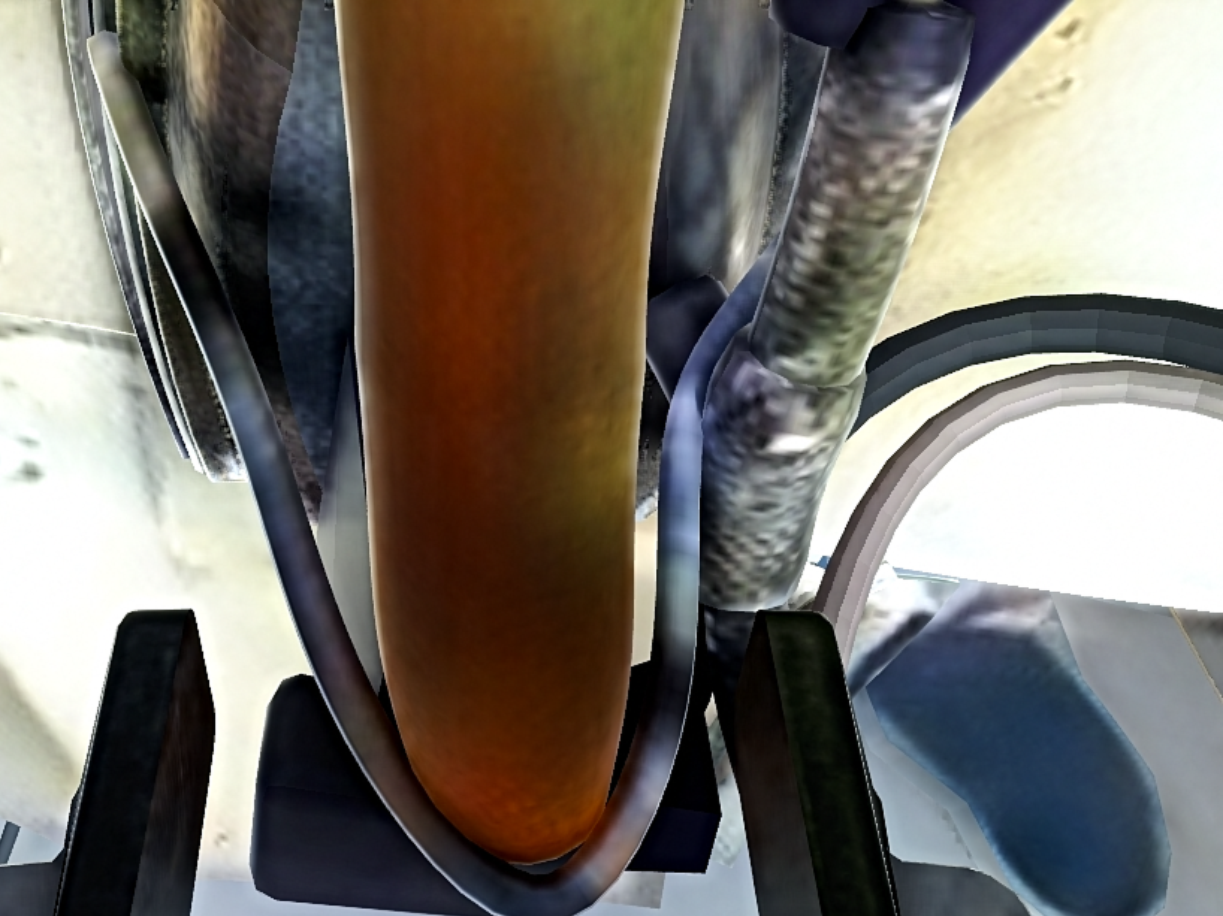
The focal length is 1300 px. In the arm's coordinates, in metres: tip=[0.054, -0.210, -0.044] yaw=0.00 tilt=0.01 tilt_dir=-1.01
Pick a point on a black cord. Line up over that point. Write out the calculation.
Black cord: pixel (923, 344)
Going straight down, the gripper lands at: (471, 578)
Offset right in the image: about 0.091 m
Offset up in the image: about -0.053 m, after correcting for the viewing angle (in raw pixels, the point is above the landing spot)
Image right, in the arm's axes = (cos(yaw), sin(yaw)) = (cos(0.00), sin(0.00)) = (1.000, 0.000)
Image up, in the arm's axes = (-sin(yaw), cos(yaw)) = (0.000, 1.000)
Move = offset right * image right + offset up * image up = 0.091 * (1.000, 0.000) + (-0.053) * (0.000, 1.000) = (0.091, -0.053) m
Goal = tip + move = (0.054, -0.210) + (0.091, -0.053) = (0.145, -0.263) m
Length of the move = sqrt(0.091^2 + (-0.053)^2) = 0.105 m
Lined up before the move (within 0.02 m)? 0.105 >= 0.02, so no
